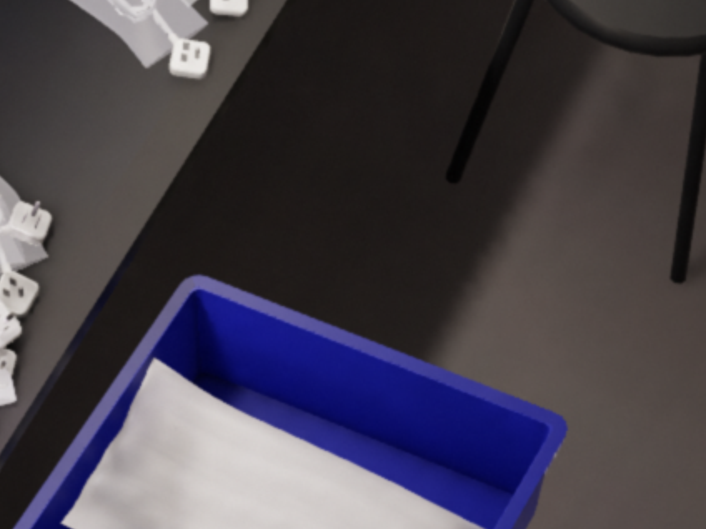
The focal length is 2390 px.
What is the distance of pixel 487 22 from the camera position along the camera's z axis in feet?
10.70

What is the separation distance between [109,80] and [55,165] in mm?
107

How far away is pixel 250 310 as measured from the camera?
231.6cm

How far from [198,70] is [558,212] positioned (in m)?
0.91

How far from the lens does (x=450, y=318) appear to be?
9.995 ft

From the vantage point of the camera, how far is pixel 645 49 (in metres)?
2.71

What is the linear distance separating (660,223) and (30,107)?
3.550 feet

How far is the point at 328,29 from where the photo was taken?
3.25 metres

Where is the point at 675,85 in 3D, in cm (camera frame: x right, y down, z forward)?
(43.2, -24.0, 322.2)

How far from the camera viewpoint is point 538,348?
9.941ft

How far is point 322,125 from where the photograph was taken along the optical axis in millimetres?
3177

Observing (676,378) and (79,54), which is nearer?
(79,54)

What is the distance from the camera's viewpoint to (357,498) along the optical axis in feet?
7.20

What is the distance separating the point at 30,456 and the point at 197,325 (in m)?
0.63

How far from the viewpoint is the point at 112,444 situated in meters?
2.25

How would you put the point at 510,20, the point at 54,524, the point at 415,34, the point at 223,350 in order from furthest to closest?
1. the point at 415,34
2. the point at 510,20
3. the point at 223,350
4. the point at 54,524

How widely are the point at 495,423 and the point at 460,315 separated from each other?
747 millimetres

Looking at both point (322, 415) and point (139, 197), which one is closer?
point (139, 197)

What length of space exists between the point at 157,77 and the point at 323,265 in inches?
30.87

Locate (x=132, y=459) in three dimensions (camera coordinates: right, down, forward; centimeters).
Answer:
(-20.4, 18.1, 221.2)

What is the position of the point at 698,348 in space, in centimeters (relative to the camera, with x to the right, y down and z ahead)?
(43.6, 10.6, 303.7)

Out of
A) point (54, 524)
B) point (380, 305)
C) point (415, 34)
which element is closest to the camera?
point (54, 524)

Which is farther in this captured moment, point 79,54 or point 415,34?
point 415,34
